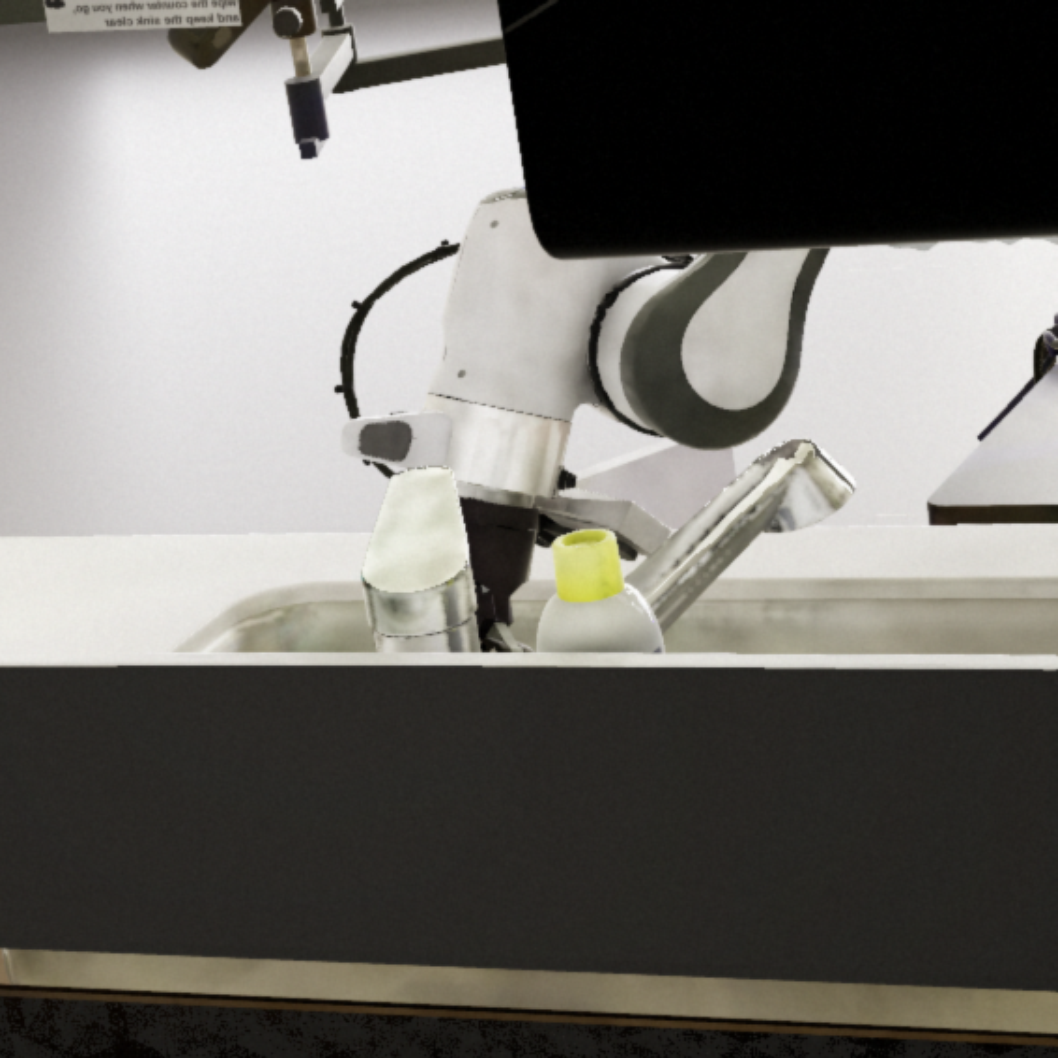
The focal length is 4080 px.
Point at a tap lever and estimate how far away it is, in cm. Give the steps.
Pixel: (430, 529)
Opposite edges: (364, 557), (469, 543)
Span in pixels = √((469 - 364)² + (557 - 543)²) = 106 px
Real span ≈ 5.3 cm
Depth = focal length × real span / span in pixels = 4080 × 5.3 / 106 = 204.0 cm
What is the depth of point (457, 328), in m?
2.37
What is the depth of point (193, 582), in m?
2.70
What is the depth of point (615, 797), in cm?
197.8
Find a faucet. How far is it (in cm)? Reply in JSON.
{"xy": [780, 481], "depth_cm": 214.0}
